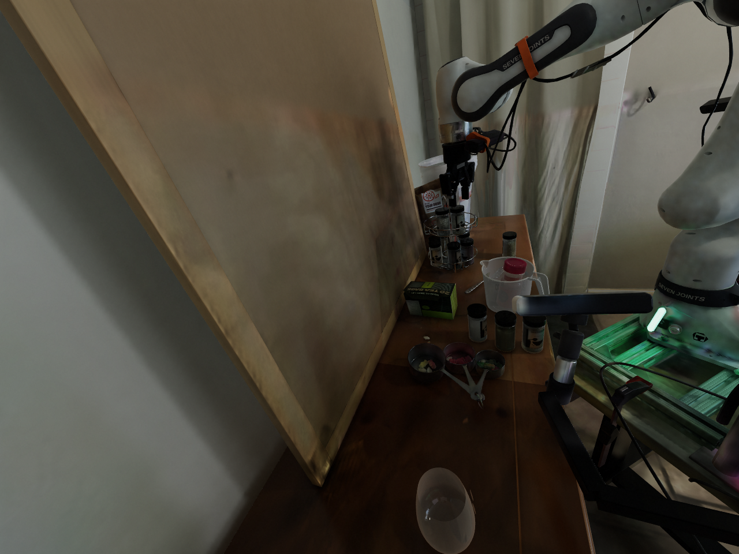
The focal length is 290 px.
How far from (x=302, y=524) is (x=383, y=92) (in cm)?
103.8

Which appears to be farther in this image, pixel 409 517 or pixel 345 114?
pixel 345 114

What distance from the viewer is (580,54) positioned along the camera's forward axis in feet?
4.41

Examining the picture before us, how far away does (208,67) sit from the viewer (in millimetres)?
346

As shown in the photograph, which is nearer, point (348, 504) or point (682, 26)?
point (348, 504)

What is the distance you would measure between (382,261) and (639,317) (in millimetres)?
691

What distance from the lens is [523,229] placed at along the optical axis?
1216 mm

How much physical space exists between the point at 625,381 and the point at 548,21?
62.50 inches

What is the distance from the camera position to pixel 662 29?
4.304ft

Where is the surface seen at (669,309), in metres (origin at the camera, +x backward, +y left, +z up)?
(-0.652, -0.684, -0.073)

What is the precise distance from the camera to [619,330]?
2.413 ft

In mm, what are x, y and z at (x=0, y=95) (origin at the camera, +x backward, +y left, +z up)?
(-268, 345, 170)

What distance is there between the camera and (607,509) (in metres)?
0.33

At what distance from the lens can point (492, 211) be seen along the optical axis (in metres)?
1.78

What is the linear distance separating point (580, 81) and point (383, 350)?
1.63m

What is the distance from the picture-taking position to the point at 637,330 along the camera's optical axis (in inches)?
29.11

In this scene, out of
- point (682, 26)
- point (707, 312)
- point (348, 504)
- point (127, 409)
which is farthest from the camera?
point (682, 26)
